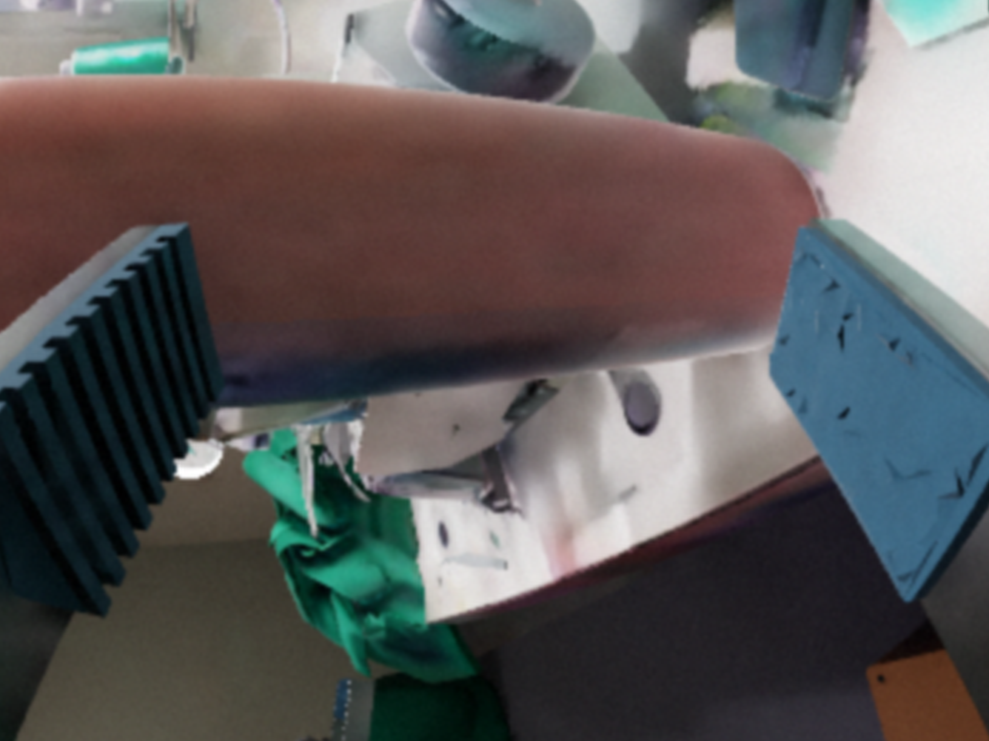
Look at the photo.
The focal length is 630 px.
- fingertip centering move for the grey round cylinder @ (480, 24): left: 2 mm; up: 28 mm
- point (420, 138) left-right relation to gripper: left
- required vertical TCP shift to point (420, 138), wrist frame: up: 6 mm
